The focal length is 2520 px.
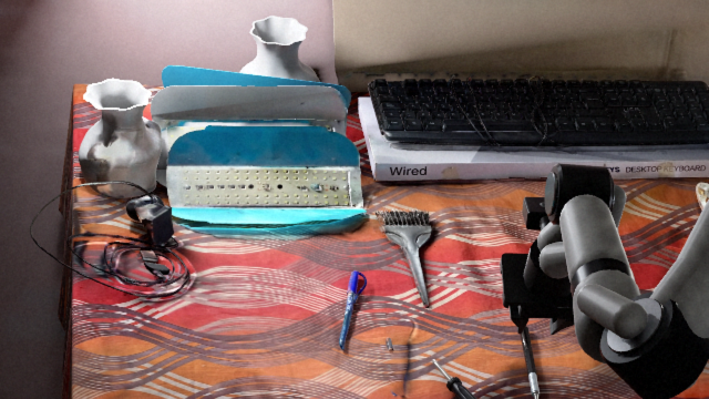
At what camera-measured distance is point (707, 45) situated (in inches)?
132.12

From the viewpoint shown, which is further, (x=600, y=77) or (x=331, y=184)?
(x=600, y=77)

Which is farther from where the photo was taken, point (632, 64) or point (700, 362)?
point (632, 64)

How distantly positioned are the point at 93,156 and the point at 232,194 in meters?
0.175

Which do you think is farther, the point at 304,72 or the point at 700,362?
the point at 304,72

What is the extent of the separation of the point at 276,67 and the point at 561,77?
40.0 cm

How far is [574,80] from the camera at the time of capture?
10.834 feet

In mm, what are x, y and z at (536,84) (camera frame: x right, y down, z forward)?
(239, -150, 3297)

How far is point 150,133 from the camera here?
3090 millimetres

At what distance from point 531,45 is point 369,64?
21.6 centimetres

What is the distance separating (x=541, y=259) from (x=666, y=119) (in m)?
0.612

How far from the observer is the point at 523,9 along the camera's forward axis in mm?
3308

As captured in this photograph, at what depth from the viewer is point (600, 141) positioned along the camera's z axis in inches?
126.05

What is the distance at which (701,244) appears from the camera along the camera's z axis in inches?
93.48

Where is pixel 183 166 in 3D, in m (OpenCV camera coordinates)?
(-0.211, -0.040, 3.103)

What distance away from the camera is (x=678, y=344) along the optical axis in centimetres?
233.7

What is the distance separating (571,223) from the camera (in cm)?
254.7
